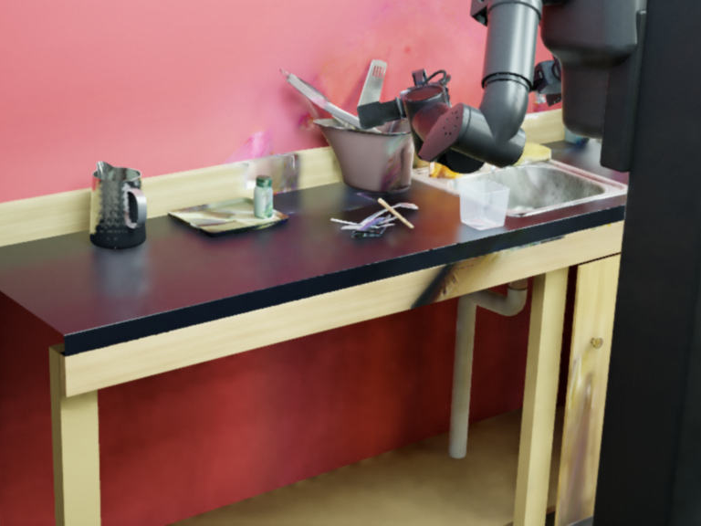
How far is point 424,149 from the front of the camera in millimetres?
2485

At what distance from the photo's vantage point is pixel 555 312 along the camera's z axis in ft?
10.529

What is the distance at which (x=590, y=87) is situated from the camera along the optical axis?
2647 mm

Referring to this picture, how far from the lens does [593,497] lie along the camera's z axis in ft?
11.282

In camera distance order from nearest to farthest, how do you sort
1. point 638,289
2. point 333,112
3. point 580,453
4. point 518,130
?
point 518,130 < point 638,289 < point 333,112 < point 580,453

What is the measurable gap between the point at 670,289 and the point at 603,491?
0.455 metres

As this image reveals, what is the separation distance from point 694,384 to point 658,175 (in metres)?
0.382

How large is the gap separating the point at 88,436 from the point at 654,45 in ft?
3.849

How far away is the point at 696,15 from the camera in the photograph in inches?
96.48

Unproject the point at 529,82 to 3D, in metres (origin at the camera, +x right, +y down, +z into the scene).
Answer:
(0.294, -0.295, 2.439)

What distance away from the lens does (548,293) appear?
10.420 feet

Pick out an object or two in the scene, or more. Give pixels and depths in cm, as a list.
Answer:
- clear box (484, 198): 297.9 cm
- green-capped container (264, 194): 299.4 cm
- metal spatula (373, 95): 329.0 cm
- cream tray (237, 221): 299.8 cm
- silver metal jug (119, 211): 280.0 cm

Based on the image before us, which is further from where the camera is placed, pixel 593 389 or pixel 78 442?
pixel 593 389

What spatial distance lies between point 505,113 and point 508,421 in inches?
63.72

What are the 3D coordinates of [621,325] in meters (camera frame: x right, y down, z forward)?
(0.494, 0.114, 2.715)

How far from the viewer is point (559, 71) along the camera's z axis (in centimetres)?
301.0

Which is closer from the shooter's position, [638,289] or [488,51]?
[488,51]

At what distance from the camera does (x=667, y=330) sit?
2628 millimetres
